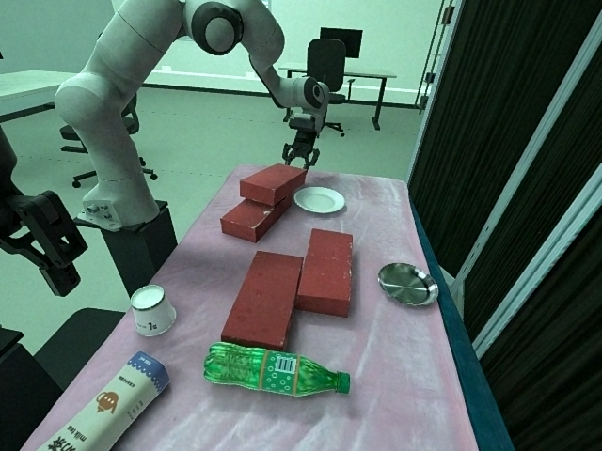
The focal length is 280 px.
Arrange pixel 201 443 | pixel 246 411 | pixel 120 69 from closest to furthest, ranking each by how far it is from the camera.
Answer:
pixel 201 443, pixel 246 411, pixel 120 69

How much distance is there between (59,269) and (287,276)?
42.8cm

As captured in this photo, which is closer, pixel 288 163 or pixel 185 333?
pixel 185 333

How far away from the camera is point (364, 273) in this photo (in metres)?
0.724

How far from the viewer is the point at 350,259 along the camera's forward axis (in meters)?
0.685

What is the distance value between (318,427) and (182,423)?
0.687ft

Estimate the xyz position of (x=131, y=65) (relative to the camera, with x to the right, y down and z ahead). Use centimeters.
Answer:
(-37.7, -35.7, 63.2)

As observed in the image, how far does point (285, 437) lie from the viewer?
0.427 meters

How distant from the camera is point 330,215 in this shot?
94.1cm

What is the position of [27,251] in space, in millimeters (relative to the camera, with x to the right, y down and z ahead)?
(-220, 21, 228)

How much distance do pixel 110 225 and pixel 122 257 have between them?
135 mm

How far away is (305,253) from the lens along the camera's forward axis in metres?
0.778

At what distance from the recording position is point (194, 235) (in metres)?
0.816

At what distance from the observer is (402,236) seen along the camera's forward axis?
0.867 metres

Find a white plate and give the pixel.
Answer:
(324, 199)

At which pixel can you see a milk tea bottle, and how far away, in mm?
(102, 423), 381 mm

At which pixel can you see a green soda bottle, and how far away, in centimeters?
(307, 377), 44.8 centimeters

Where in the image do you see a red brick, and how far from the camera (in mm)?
(276, 186), 833 mm

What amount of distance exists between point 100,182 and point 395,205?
3.021 feet

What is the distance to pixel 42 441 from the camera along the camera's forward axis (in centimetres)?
40.8

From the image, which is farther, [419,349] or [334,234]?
[334,234]
